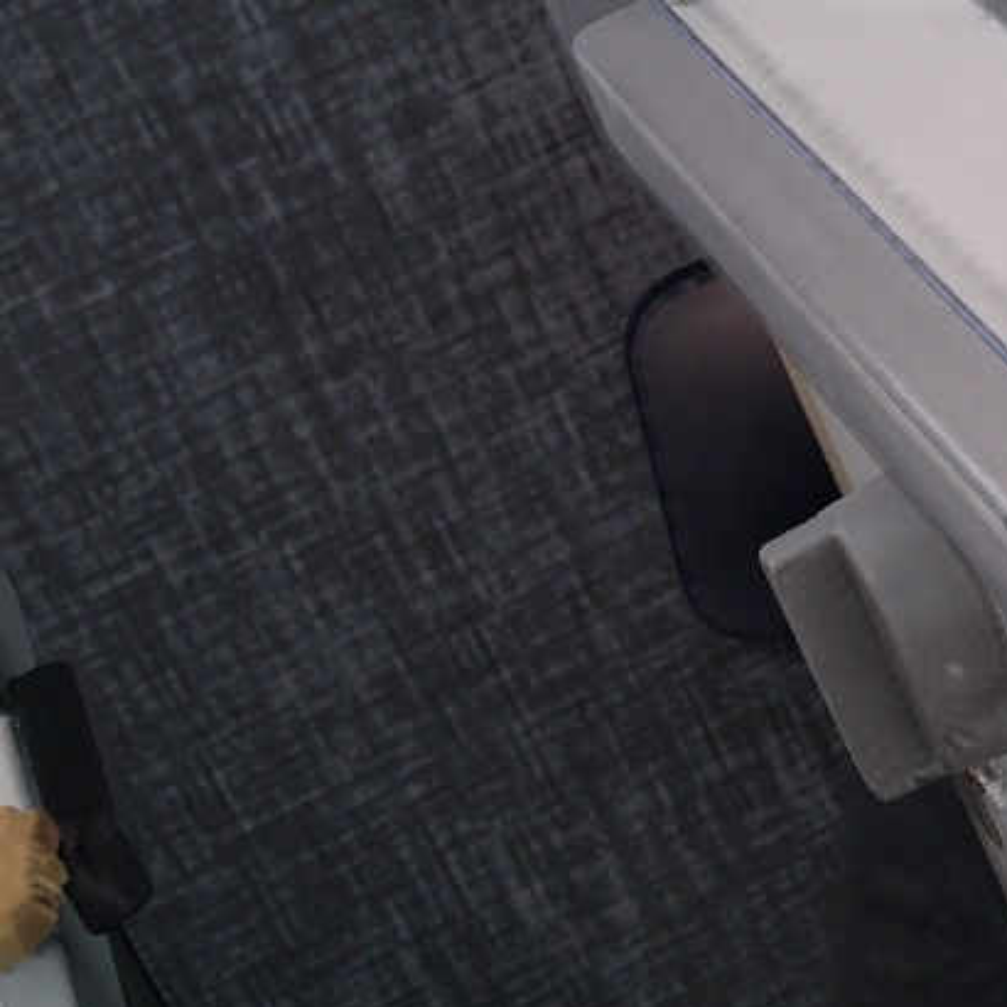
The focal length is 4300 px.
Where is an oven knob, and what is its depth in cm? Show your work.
Pixel: (870, 573)
Edges: (839, 501), (966, 768)
Size in the image = sqrt((966 - 839)^2 + (768 - 501)^2) = 296 px
Physical size: about 3.8 cm
Distance from the camera = focal length * physical size / size in the image = 4300 * 3.8 / 296 = 55.2 cm
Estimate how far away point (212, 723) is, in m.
0.738
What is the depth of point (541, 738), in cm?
75.8
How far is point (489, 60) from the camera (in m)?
0.711
